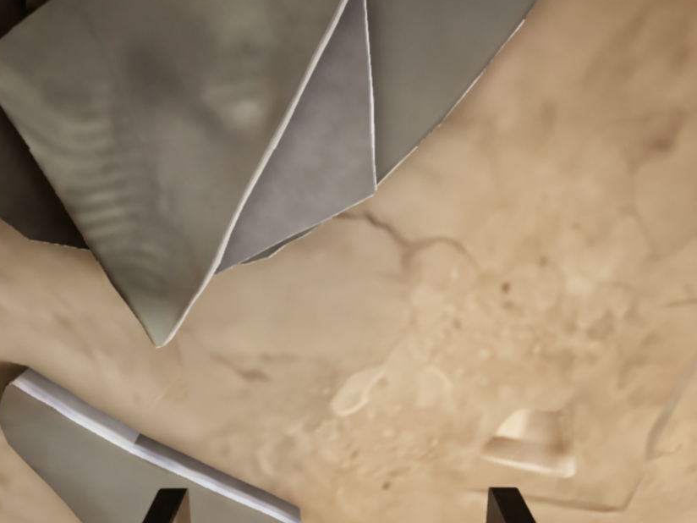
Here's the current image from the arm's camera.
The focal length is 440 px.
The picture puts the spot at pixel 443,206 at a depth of 0.240 m.
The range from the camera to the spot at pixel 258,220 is 0.196 m.
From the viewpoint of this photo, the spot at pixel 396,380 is 0.279 m away.
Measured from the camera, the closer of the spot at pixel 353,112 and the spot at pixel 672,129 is the spot at pixel 353,112.
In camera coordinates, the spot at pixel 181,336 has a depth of 0.259 m.
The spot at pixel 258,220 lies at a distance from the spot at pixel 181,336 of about 0.107 m.
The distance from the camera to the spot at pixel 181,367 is 0.267 m.
